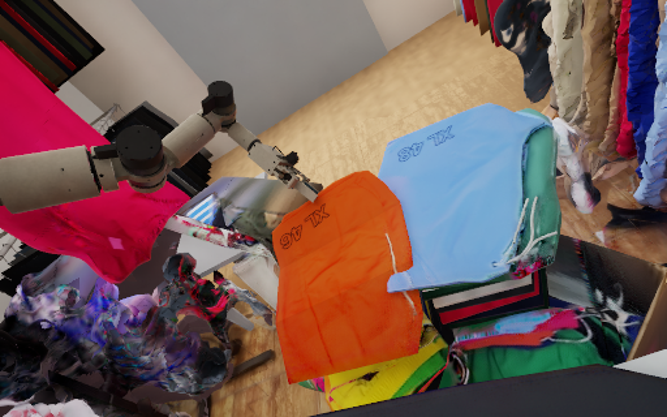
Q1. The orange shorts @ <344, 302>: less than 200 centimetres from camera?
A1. yes

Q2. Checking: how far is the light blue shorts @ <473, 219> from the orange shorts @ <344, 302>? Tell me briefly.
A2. I get 27.2 centimetres.

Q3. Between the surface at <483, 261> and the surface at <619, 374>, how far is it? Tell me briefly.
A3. I get 35.1 centimetres.

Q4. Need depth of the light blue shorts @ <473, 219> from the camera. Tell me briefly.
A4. That's 64.3 centimetres.

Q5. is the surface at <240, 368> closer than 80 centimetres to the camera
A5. no

